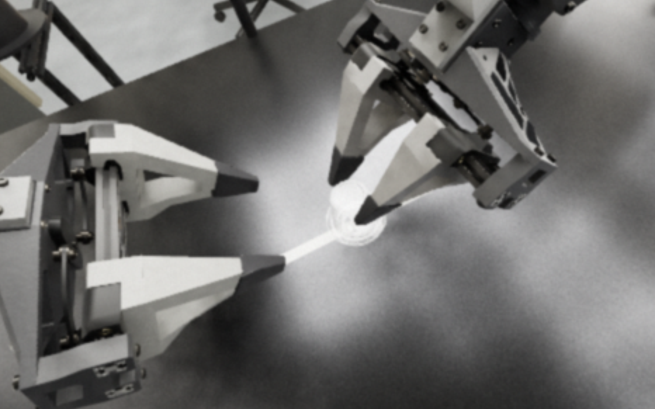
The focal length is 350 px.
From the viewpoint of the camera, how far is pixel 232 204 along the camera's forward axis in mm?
332

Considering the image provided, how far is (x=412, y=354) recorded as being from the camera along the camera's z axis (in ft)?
0.760

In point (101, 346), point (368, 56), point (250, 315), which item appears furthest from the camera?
point (250, 315)

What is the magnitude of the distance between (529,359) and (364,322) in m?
0.107

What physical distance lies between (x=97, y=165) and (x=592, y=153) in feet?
1.151

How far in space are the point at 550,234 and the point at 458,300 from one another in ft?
0.282

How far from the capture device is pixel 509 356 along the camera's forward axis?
0.217 metres

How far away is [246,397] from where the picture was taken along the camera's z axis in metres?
0.245

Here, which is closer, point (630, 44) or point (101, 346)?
point (101, 346)

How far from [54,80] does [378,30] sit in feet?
2.325

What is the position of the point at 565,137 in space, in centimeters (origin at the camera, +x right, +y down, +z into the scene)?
(20.7, -5.8, 28.5)

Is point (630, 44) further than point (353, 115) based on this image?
Yes

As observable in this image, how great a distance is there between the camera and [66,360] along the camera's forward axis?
0.147 metres

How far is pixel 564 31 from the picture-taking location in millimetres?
349

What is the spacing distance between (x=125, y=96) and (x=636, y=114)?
54.7 centimetres

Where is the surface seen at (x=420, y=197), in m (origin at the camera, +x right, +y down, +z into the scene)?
(0.080, -0.006, 0.289)

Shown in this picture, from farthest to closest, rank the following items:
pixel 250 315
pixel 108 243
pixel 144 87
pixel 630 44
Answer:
pixel 144 87 → pixel 630 44 → pixel 250 315 → pixel 108 243

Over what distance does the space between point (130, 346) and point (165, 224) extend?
200 mm

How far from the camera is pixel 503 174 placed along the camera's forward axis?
0.530ft

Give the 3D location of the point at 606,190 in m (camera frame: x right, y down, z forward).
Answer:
(0.217, -0.011, 0.253)

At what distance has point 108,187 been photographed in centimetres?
20.7

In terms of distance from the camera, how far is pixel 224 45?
47.3 centimetres

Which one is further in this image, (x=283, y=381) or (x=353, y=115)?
(x=283, y=381)
